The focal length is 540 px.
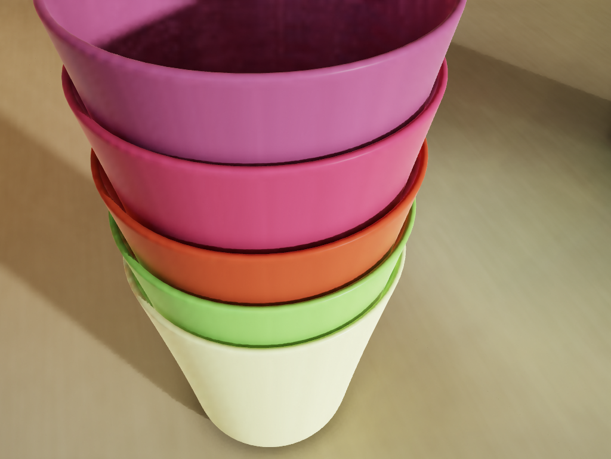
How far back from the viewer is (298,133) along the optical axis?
0.272ft

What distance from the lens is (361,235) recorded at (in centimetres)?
10.5

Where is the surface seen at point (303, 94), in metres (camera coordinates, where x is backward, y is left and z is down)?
(-0.077, 0.000, -0.019)

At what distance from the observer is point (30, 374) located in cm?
21.3

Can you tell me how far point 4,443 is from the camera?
195 mm

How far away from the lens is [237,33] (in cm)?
14.3

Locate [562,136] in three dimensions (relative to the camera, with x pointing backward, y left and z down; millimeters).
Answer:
(-329, -156, -56)

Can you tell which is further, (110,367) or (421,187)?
(421,187)

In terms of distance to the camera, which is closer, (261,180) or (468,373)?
(261,180)

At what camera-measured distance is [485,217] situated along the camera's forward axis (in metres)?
0.280

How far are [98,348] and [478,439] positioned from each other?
0.499 ft

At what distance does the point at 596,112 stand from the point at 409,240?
17.7 centimetres

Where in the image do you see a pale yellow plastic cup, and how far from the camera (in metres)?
(302, 376), 0.140 metres

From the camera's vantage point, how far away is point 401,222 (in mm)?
119

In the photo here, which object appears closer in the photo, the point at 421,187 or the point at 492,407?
the point at 492,407

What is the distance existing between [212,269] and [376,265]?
1.56 inches

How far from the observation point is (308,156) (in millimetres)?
88

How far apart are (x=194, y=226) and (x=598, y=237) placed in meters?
0.239
